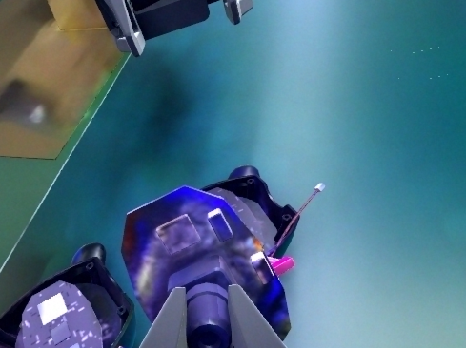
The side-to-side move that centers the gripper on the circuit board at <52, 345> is 8.3cm left.
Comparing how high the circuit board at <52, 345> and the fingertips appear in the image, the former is lower.
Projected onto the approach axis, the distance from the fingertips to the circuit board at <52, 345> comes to 7.9cm.
